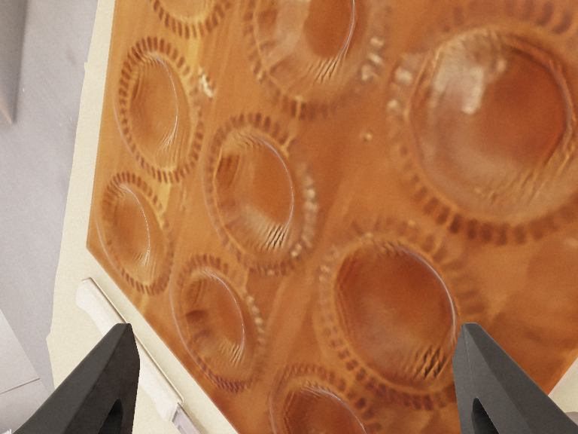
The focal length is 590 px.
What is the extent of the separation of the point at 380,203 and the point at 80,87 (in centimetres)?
23.2

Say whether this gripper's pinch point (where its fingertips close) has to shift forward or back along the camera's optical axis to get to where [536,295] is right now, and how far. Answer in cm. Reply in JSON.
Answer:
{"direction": "forward", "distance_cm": 1.9}

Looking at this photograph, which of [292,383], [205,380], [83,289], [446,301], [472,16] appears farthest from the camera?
[83,289]

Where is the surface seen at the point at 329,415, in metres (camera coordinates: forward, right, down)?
(0.221, 0.015, 0.074)

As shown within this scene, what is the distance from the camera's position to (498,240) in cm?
15.1

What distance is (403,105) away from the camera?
0.530 ft

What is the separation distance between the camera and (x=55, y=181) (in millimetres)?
392

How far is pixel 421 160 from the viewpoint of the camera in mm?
161

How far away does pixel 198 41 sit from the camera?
220mm

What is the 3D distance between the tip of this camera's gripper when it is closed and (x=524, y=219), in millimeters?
63

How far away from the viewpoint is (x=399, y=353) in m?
0.19

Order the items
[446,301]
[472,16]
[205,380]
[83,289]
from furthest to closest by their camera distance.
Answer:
[83,289], [205,380], [446,301], [472,16]

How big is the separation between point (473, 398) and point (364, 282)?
7.8 centimetres

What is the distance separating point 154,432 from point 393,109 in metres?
0.28

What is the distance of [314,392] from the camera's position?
218 mm

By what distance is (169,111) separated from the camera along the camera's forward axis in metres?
0.25

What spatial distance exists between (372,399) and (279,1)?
0.13m

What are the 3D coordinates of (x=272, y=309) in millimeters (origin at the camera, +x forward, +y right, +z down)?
(222, -6, 34)

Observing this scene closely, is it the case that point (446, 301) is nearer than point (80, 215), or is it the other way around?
point (446, 301)

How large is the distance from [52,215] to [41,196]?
0.057ft

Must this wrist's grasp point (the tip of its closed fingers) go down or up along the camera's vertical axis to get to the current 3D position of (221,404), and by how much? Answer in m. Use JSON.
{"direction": "down", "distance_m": 0.055}

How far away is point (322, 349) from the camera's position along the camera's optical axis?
8.14 inches

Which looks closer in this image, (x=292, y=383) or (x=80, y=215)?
(x=292, y=383)

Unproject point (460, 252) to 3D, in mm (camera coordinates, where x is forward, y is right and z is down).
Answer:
(159, 46, 9)

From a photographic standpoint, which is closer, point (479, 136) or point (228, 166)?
point (479, 136)

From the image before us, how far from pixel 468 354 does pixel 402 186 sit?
6.1 centimetres

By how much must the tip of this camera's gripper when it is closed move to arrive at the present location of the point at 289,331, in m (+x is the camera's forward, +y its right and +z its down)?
(0.089, -0.001, 0.015)
